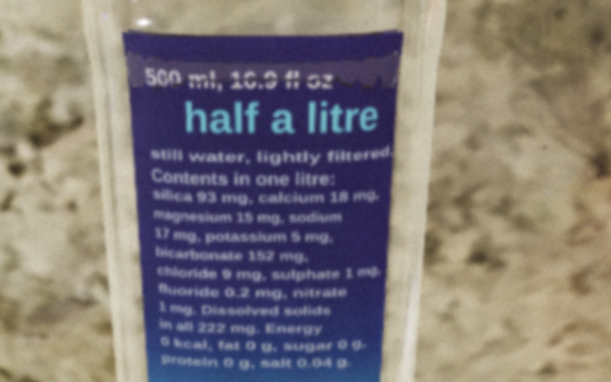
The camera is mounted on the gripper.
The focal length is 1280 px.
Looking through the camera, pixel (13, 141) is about 28cm away.
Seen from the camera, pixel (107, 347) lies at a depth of 31cm.
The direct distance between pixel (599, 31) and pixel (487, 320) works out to 8cm.
